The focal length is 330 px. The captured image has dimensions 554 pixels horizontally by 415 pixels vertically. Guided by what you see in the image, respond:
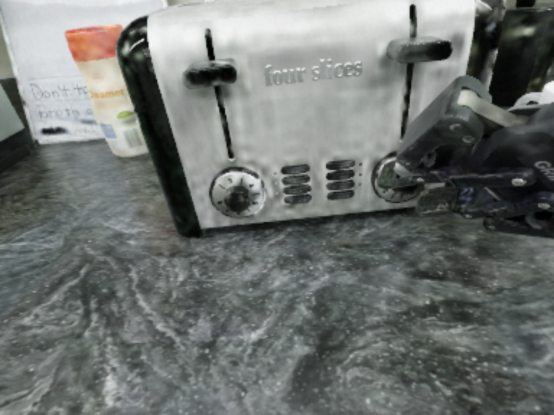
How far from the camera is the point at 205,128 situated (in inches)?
10.21

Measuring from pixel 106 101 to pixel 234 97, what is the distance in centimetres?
30.4

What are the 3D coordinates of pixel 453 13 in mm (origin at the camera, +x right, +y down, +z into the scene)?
(119, -131, 222)

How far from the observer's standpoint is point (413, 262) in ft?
0.859

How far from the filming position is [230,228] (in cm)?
32.9

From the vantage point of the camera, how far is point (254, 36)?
8.98 inches

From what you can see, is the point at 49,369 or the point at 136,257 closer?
the point at 49,369

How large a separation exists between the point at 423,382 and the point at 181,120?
0.237 metres

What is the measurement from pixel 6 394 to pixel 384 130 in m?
0.313

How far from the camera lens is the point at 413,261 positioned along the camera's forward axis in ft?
0.863

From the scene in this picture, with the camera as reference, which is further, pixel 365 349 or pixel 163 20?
pixel 163 20

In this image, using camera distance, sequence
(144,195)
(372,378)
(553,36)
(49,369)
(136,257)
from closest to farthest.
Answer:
(372,378) → (49,369) → (136,257) → (144,195) → (553,36)

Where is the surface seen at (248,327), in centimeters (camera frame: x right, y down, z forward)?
(-1.9, 8.3, 22.9)

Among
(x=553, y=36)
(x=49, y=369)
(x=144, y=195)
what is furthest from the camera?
(x=553, y=36)

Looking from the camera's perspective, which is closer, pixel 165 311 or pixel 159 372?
pixel 159 372

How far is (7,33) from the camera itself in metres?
0.558

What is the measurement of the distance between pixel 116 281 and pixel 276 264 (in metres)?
0.136

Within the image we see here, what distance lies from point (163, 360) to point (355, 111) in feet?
0.725

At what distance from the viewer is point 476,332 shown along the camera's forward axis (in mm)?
206

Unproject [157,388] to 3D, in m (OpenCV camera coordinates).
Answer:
(-0.071, 0.108, 0.200)

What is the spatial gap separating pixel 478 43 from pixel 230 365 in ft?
0.896

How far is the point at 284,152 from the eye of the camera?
10.67 inches

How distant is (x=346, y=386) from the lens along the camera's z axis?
0.616ft
